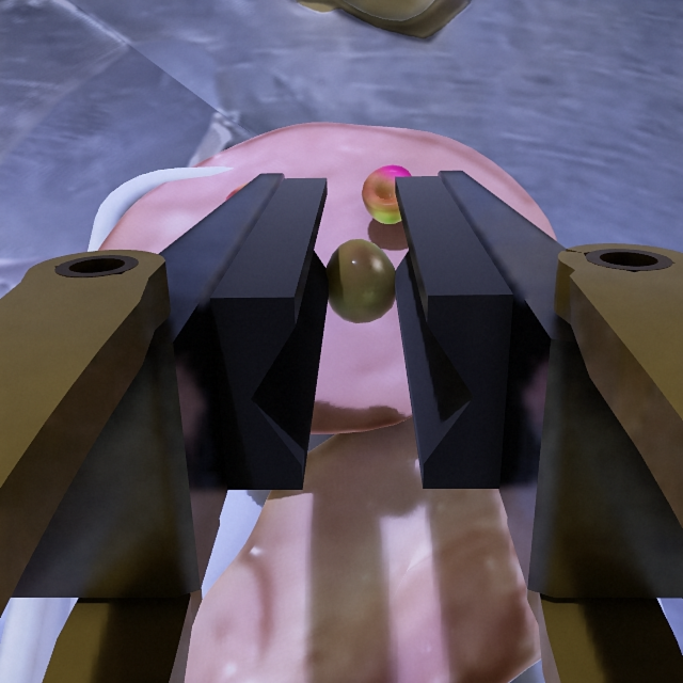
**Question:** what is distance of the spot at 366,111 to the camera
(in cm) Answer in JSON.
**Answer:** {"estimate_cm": 26.8}

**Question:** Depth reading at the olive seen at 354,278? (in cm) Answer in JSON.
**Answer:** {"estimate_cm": 12.5}

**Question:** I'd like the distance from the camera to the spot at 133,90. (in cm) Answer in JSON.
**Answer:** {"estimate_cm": 28.1}

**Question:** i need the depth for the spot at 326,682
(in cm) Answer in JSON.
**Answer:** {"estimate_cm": 14.3}

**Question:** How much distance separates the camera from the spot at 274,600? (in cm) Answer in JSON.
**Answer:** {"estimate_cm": 15.0}

